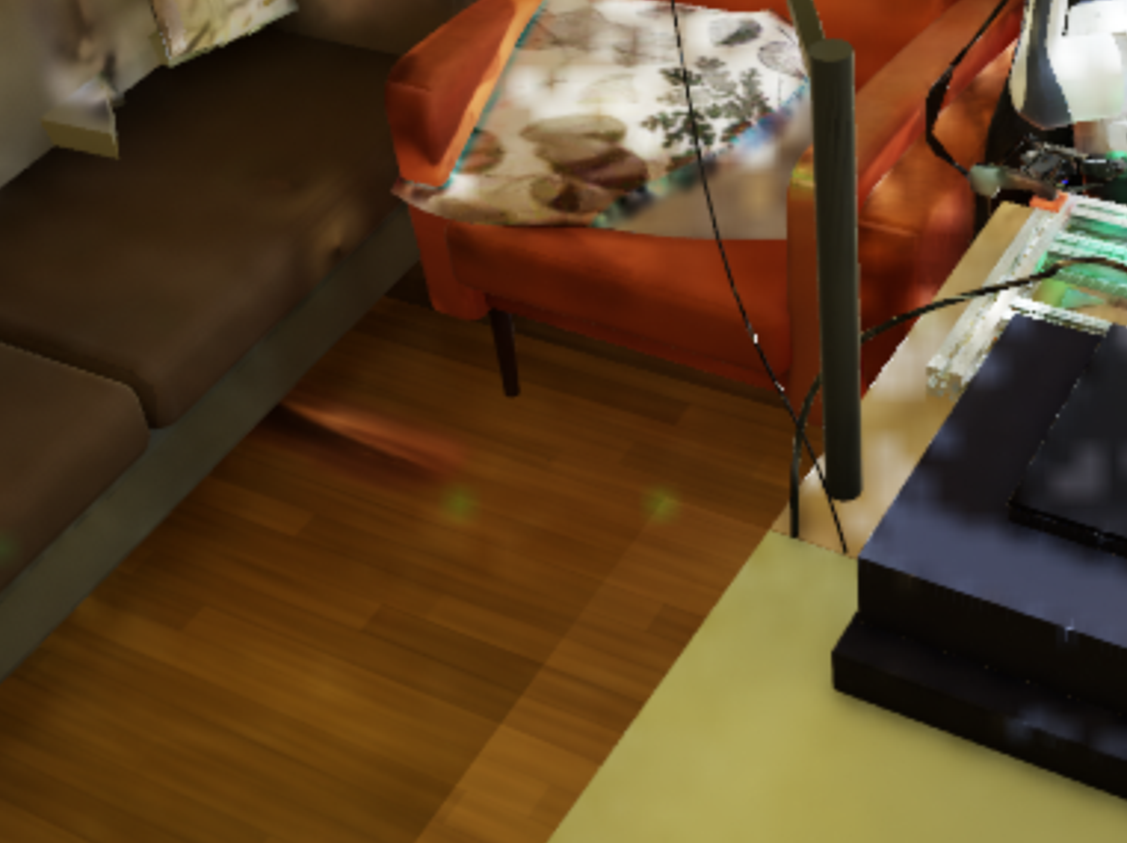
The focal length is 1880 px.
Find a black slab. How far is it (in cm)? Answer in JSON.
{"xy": [1101, 755], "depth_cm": 146.6}
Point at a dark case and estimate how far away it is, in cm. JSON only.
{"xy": [1087, 649], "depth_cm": 146.7}
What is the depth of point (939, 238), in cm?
235.3
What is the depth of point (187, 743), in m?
2.632
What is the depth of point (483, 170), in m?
2.732
